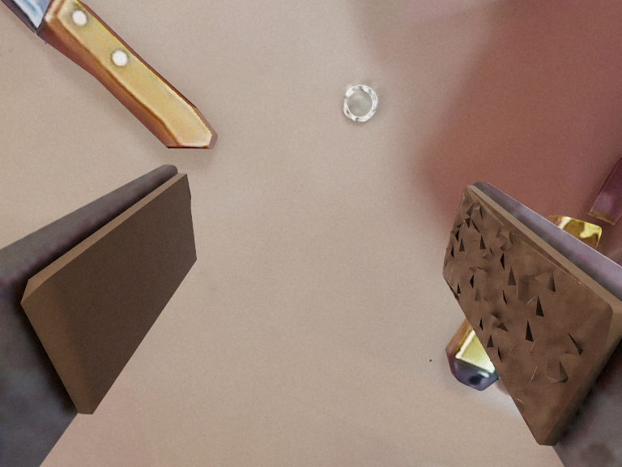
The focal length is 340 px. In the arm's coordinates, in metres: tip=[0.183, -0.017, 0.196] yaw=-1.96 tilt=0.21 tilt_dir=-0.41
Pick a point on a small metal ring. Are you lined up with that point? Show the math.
Small metal ring: pixel (344, 100)
Spot straight below the gripper: (320, 178)
Error right in the picture ~ 0.013 m
Error up in the picture ~ 0.051 m
Picture right, in the arm's axes = (cos(yaw), sin(yaw)) = (cos(-1.96), sin(-1.96)) = (-0.379, -0.925)
Picture up, in the arm's axes = (-sin(yaw), cos(yaw)) = (0.925, -0.379)
Move = error right * picture right + error up * picture up = 0.013 * (-0.379, -0.925) + 0.051 * (0.925, -0.379) = (0.042, -0.031) m
New position = tip + move = (0.183, -0.017) + (0.042, -0.031) = (0.225, -0.048) m
Length of the move = sqrt(0.042**2 + (-0.031)**2) = 0.052 m
Lined up (within 0.02 m)? 0.052 >= 0.02, so no
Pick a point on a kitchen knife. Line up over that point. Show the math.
Kitchen knife: pixel (175, 130)
Spot straight below the gripper: (320, 178)
Error right in the picture ~ -0.092 m
Error up in the picture ~ 0.026 m
Picture right, in the arm's axes = (cos(yaw), sin(yaw)) = (cos(-1.96), sin(-1.96)) = (-0.379, -0.925)
Picture up, in the arm's axes = (-sin(yaw), cos(yaw)) = (0.925, -0.379)
Move = error right * picture right + error up * picture up = -0.092 * (-0.379, -0.925) + 0.026 * (0.925, -0.379) = (0.059, 0.075) m
New position = tip + move = (0.183, -0.017) + (0.059, 0.075) = (0.242, 0.058) m
Length of the move = sqrt(0.059**2 + 0.075**2) = 0.095 m
Lined up before the move (within 0.02 m)? 0.095 >= 0.02, so no
